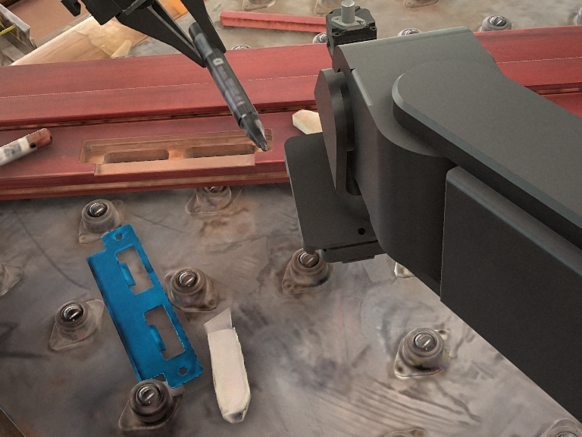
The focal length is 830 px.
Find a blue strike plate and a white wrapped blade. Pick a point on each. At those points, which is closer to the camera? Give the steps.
Blue strike plate: at (120, 308), depth ≈ 56.6 cm
White wrapped blade: at (233, 401), depth ≈ 50.9 cm
Comparison: 50.9 < 56.6
Closer to the camera: white wrapped blade
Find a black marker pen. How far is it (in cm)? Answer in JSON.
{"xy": [228, 89], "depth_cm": 55.3}
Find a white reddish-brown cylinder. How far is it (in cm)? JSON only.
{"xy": [36, 141], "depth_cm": 61.1}
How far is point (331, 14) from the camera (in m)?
0.474
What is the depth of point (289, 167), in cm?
44.6
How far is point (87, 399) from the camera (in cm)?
52.6
